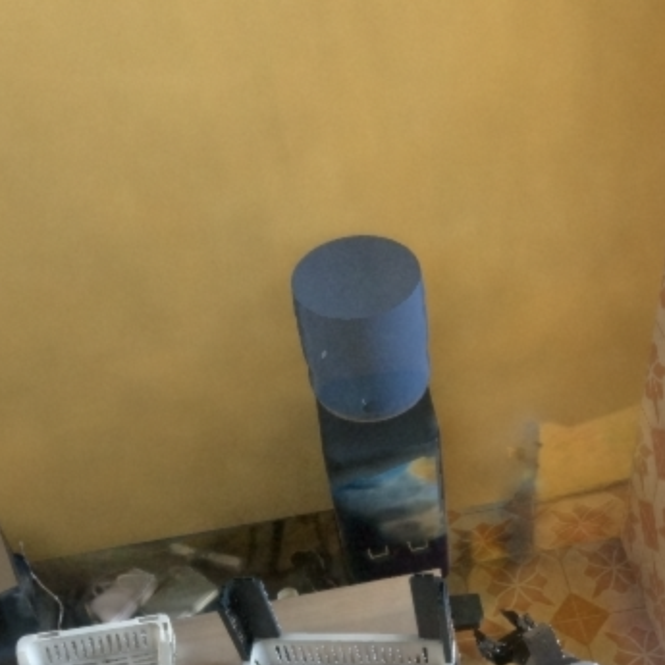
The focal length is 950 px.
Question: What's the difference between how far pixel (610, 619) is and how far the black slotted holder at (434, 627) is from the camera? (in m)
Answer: Looks like 0.89 m.

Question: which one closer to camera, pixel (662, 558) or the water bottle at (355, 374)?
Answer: The water bottle at (355, 374), it seems.

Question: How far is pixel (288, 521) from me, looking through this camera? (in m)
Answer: 2.60 m, roughly.

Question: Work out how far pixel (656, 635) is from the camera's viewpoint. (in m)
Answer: Roughly 2.61 m.

